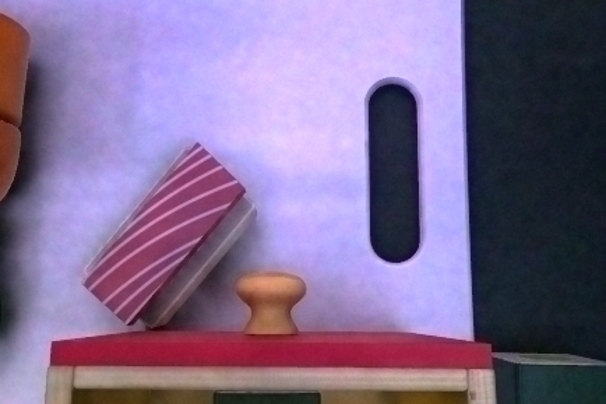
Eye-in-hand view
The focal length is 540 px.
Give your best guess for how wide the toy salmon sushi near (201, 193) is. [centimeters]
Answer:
2.5 cm.
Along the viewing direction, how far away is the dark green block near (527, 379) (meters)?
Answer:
0.196 m.
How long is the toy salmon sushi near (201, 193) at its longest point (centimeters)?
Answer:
6.7 cm.
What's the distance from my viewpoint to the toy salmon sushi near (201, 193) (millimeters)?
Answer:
204 mm.
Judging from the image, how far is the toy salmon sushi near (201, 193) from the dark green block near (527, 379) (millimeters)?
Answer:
137 mm.
